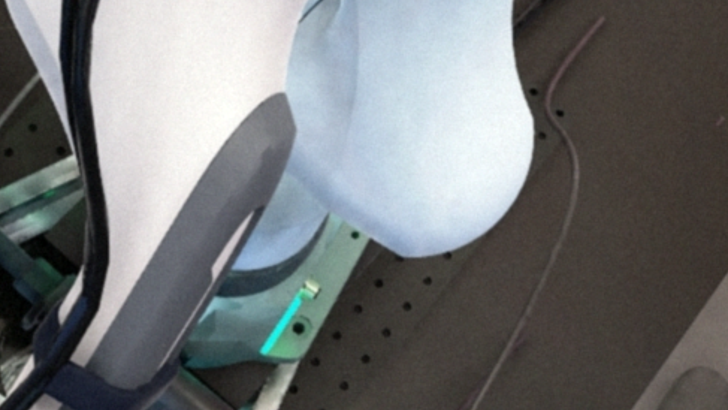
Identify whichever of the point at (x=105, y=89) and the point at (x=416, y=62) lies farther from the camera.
point at (x=416, y=62)
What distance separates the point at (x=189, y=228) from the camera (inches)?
22.8
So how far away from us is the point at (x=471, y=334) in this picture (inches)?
51.1
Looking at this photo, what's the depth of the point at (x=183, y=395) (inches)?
44.8
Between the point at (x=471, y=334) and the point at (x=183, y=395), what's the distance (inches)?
9.8
